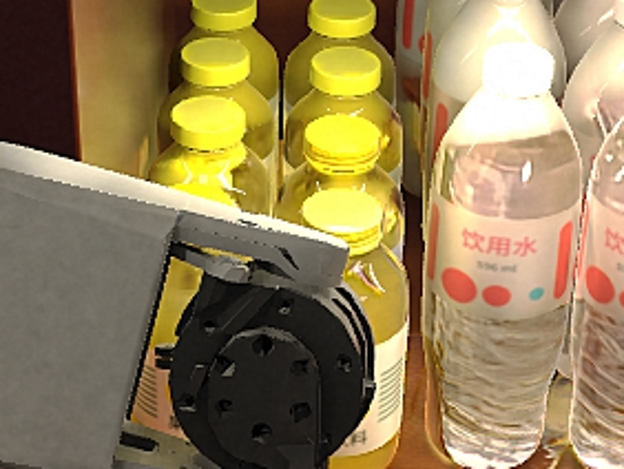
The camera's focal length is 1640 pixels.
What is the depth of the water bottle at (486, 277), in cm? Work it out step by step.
Actual size ≈ 7.0 cm
Edges: (422, 271), (573, 285)
Apparent size = √((573 - 422)² + (285 - 271)²) = 152 px
Depth = focal length · actual size / apparent size = 1640 · 7.0 / 152 = 75.5 cm
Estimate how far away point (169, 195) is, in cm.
53.9
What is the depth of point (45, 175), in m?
0.51
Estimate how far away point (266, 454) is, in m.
0.50
